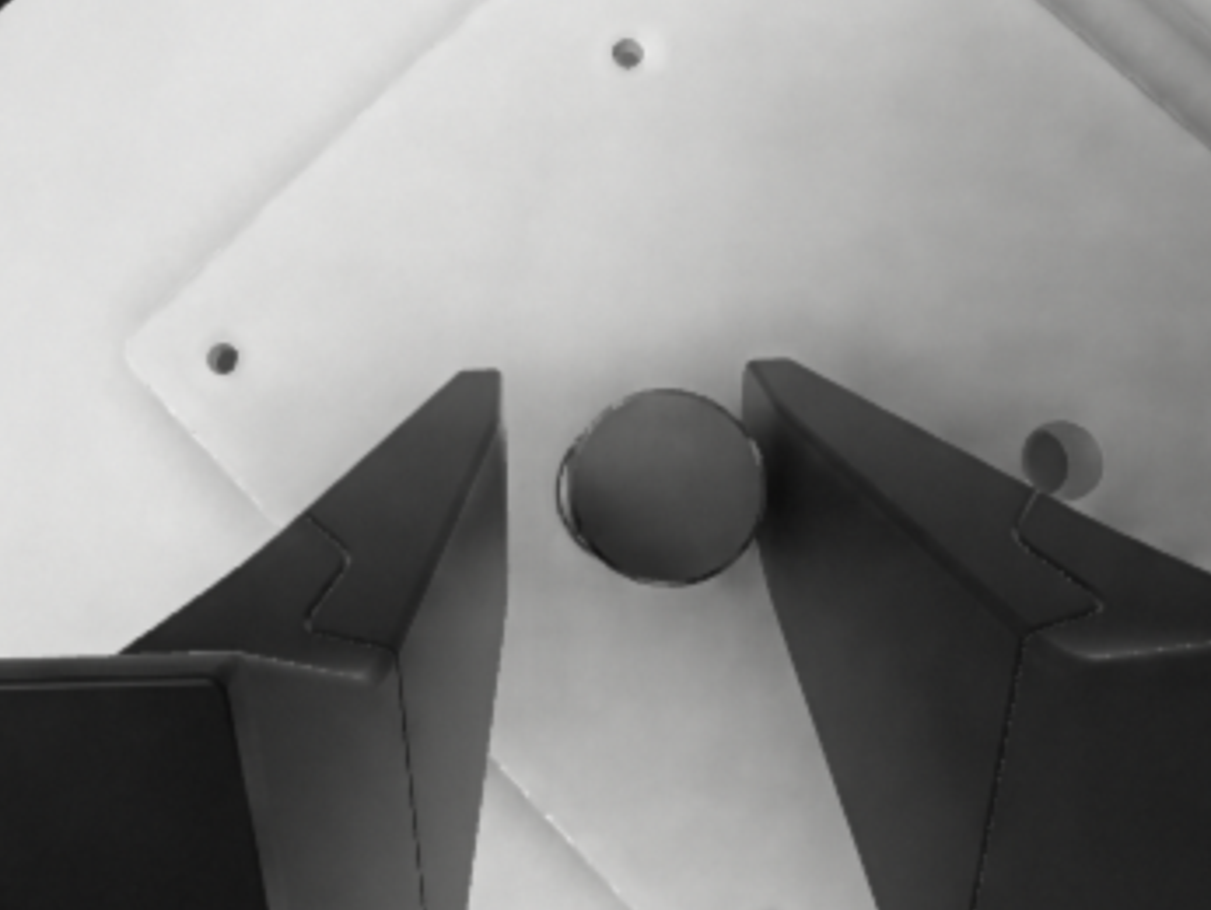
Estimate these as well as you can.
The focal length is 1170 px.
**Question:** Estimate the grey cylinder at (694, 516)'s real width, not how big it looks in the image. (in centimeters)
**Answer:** 1.6 centimeters

